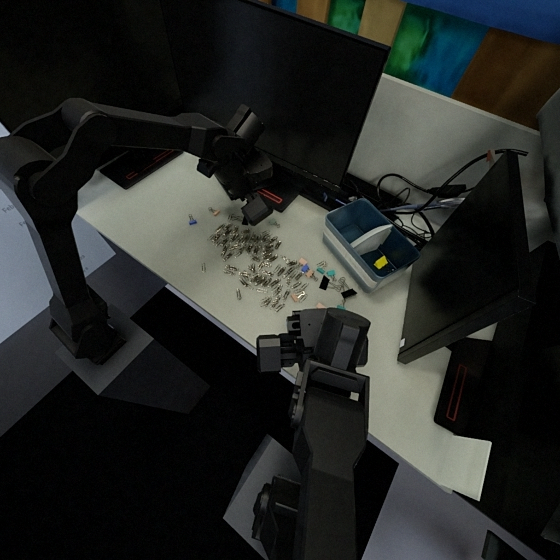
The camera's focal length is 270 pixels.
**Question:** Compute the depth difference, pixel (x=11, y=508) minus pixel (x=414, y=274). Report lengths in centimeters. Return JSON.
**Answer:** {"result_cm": 32.7}

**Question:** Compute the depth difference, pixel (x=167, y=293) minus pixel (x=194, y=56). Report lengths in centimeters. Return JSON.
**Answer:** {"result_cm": 83.9}

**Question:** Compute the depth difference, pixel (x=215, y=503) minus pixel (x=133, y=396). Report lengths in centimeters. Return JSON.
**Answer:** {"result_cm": 37.2}

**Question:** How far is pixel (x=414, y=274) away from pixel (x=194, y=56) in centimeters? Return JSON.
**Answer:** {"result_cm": 70.6}

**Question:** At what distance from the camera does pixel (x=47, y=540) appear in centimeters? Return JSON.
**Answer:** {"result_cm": 93.9}

